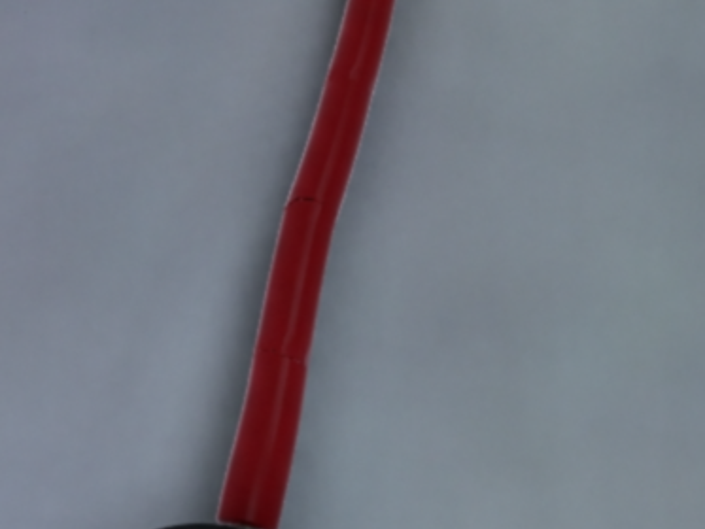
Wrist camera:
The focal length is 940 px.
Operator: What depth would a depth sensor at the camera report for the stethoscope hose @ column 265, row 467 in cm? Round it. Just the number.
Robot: 12
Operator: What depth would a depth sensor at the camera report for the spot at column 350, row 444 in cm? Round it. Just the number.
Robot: 16
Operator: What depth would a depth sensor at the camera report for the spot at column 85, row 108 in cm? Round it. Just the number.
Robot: 16
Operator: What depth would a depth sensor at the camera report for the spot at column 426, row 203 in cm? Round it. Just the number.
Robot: 17
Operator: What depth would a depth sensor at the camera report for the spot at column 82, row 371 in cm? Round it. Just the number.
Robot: 15
